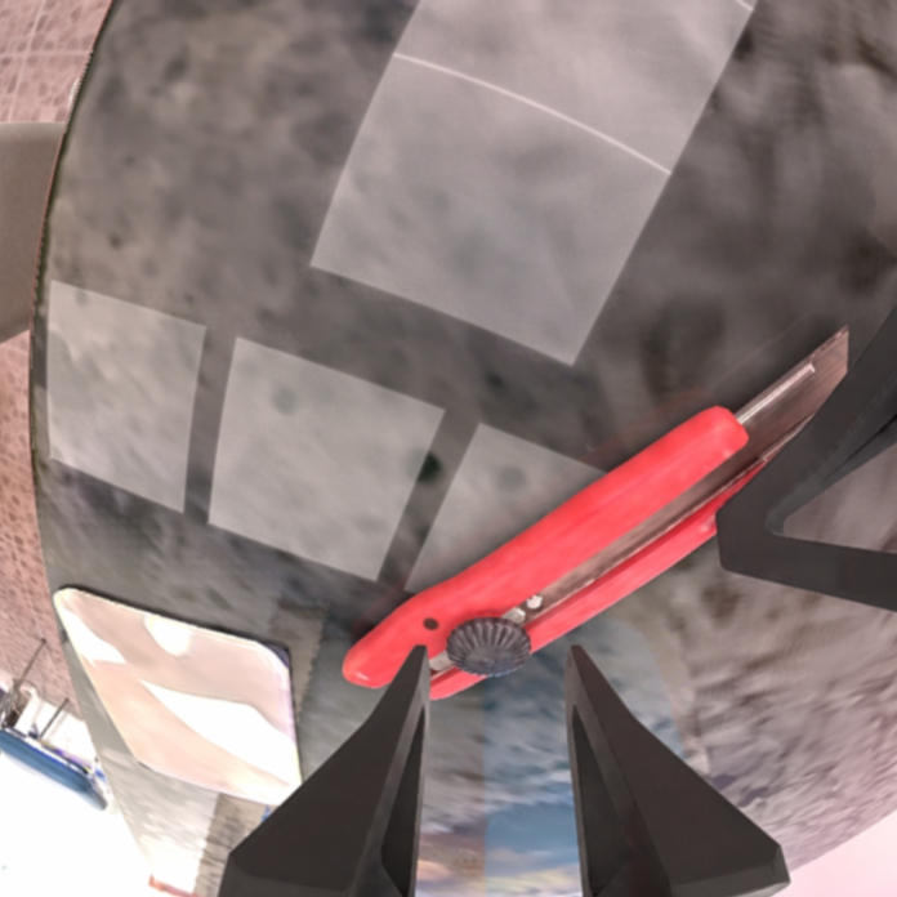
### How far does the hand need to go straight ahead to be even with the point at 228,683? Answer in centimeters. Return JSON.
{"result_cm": 1.6}

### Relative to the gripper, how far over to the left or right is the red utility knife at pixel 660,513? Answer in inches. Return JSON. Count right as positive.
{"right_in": 1.5}

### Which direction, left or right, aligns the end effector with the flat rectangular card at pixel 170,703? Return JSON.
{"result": "left"}

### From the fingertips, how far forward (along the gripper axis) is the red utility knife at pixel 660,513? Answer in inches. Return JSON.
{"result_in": 0.5}

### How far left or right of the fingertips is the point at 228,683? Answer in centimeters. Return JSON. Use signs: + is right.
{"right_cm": -9.8}

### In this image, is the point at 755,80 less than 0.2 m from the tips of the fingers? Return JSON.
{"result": true}

